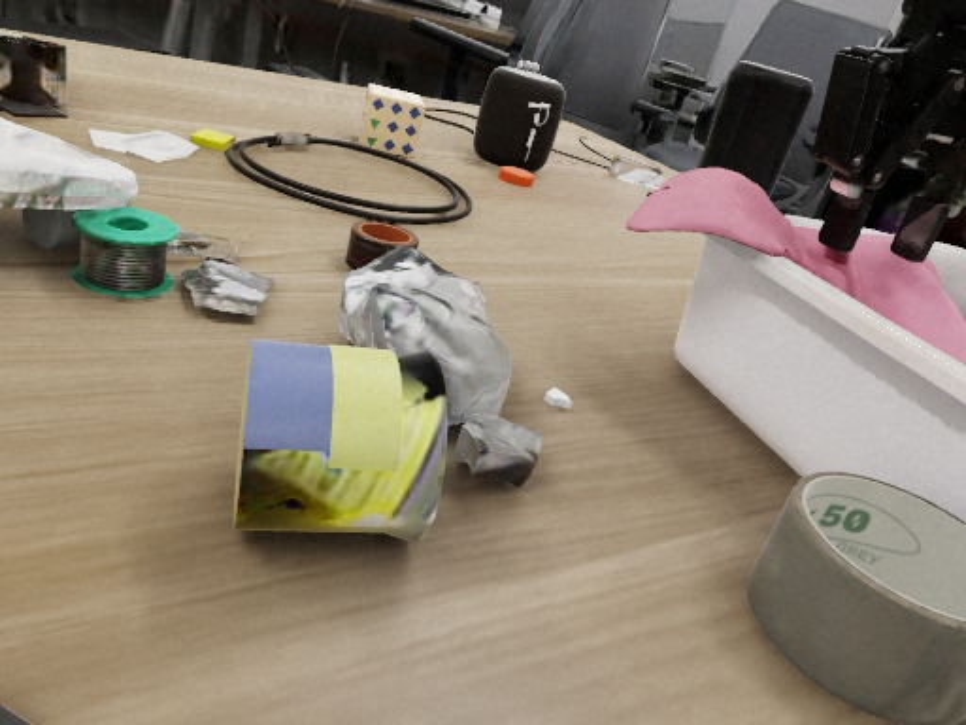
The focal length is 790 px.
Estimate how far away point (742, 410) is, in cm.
43.8
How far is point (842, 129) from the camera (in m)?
0.41
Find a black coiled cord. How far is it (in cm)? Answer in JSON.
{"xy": [231, 159], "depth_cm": 64.0}
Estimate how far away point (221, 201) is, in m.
0.56
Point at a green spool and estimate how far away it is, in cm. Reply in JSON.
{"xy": [134, 272], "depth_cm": 39.6}
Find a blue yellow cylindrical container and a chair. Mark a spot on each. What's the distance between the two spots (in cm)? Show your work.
Blue yellow cylindrical container: at (353, 429), depth: about 24.6 cm
Chair: at (448, 38), depth: about 163.5 cm
Difference in the image plane: about 69.1 cm
Depth difference = 163.5 - 24.6 = 138.9 cm
Total distance = sqrt(difference in the image plane^2 + depth difference^2) = sqrt(69.1^2 + 138.9^2) = 155.1 cm
